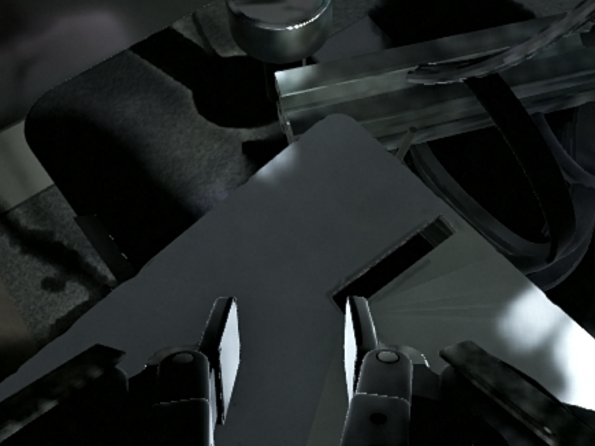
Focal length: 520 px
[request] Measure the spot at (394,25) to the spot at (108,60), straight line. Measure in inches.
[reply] 7.9 in
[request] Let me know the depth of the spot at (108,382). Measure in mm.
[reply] 120 mm
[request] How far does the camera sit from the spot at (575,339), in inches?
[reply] 8.0 in
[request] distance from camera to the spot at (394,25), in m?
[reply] 0.360 m
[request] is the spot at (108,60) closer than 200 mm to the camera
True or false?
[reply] false
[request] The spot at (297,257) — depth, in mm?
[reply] 221 mm
